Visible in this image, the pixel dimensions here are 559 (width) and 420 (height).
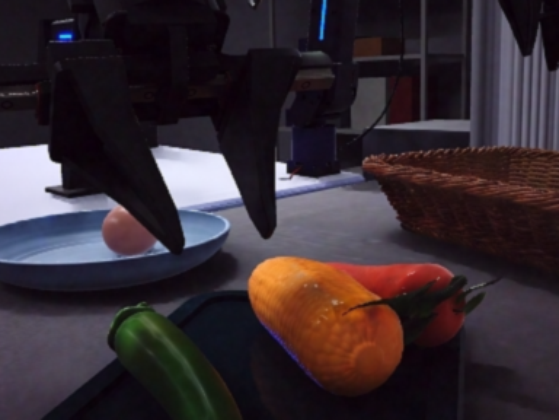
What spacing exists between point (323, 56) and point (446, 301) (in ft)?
0.441

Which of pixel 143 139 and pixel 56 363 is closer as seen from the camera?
pixel 143 139

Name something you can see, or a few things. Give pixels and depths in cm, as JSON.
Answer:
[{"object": "green pepper", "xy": [157, 349], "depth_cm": 29.2}, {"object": "brown wicker basket", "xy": [516, 213], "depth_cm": 48.7}, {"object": "yellow-orange vegetable", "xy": [297, 309], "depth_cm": 30.7}, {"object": "red carrot", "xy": [440, 301], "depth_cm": 32.1}]

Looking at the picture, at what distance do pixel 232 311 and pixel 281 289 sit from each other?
94mm

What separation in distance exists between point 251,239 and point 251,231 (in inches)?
1.44

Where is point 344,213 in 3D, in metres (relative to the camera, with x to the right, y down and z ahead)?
(0.067, 0.004, 0.730)

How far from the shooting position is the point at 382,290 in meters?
0.344

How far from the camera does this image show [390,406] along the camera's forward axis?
0.959 ft

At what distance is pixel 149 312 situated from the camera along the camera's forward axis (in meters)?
0.322

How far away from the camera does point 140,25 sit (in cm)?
29.3

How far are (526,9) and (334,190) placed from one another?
30.5cm

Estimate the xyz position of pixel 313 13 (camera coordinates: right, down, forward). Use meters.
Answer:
(0.044, -0.253, 0.909)

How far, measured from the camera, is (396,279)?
0.338 metres

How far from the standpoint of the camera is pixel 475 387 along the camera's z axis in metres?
0.319

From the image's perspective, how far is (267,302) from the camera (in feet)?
1.115

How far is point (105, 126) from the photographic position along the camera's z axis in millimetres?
278

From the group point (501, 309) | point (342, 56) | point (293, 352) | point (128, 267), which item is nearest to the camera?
point (293, 352)

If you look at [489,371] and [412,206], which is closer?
[489,371]
